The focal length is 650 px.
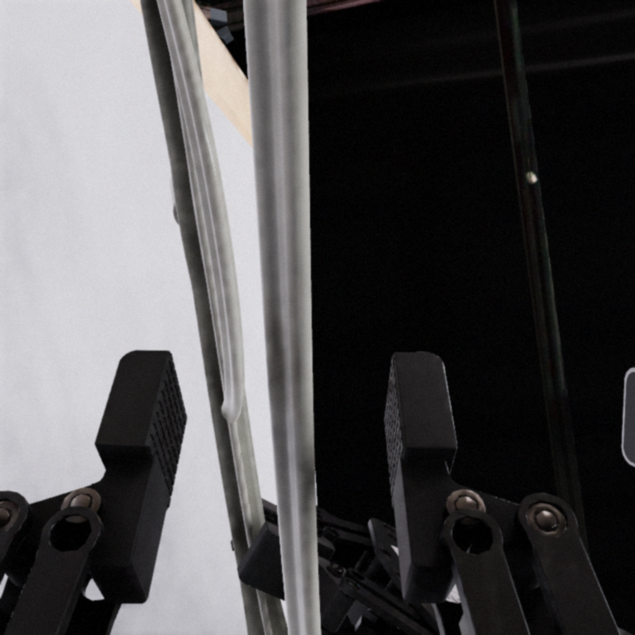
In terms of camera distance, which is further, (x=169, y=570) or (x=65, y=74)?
(x=169, y=570)

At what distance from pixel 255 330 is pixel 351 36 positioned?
1.51 m

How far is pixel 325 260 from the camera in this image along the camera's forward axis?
1715 mm

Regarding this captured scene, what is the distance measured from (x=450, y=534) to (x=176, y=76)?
0.344 ft

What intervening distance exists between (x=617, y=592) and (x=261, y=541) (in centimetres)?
165.6

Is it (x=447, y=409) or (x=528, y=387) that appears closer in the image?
(x=447, y=409)

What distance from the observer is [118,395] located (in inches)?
3.81

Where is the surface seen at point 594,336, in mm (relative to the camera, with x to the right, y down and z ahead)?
(677, 45, 1574)

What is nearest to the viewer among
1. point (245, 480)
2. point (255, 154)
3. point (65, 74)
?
point (255, 154)

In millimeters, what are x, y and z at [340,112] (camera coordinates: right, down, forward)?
(59, -534, 1678)

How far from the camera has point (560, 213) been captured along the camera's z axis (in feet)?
5.25

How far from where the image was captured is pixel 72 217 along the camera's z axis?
0.29 metres

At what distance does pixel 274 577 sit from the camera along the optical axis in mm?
204

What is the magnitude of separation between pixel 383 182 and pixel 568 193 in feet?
1.50

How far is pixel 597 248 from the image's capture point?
1576 millimetres

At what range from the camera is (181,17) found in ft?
0.44

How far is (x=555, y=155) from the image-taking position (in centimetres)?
157.0

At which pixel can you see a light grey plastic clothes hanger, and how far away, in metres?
[272,36], 0.069 metres
